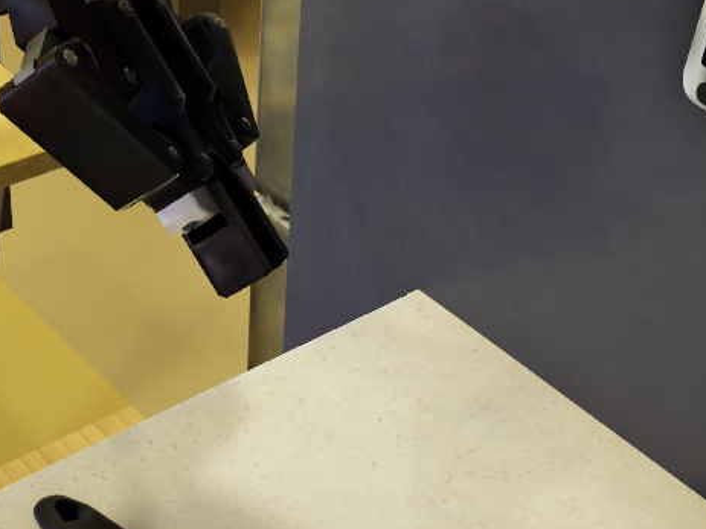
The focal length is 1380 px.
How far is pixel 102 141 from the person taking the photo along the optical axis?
44.0cm

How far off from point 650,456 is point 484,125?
0.678 feet

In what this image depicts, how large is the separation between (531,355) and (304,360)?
135 mm

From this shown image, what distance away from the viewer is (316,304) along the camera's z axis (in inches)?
38.80

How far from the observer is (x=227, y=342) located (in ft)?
7.387

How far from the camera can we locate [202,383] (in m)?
2.165

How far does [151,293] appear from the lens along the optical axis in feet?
7.692

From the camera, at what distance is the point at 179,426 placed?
764 millimetres

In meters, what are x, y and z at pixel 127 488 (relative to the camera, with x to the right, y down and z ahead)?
(-0.118, 0.117, 0.723)

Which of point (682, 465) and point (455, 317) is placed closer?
point (682, 465)

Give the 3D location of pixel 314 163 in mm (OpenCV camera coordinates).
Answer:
(-26, -68, 927)

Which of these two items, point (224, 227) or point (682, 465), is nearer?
point (224, 227)

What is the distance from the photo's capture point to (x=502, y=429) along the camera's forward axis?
30.68 inches

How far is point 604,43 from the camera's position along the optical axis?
2.255 ft

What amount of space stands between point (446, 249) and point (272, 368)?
13.1 cm

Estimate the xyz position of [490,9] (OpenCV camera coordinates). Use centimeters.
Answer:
(7.4, -13.8, 74.4)

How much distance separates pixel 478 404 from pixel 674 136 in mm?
207

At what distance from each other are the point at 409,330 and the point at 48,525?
0.880ft

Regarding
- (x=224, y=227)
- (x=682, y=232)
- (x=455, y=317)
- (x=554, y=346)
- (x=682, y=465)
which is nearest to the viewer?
(x=224, y=227)

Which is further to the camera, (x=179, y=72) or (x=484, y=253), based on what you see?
(x=484, y=253)

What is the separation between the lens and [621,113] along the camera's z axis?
695 mm

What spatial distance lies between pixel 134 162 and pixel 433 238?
0.424 m

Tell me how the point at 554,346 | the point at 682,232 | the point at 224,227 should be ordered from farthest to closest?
the point at 554,346 → the point at 682,232 → the point at 224,227
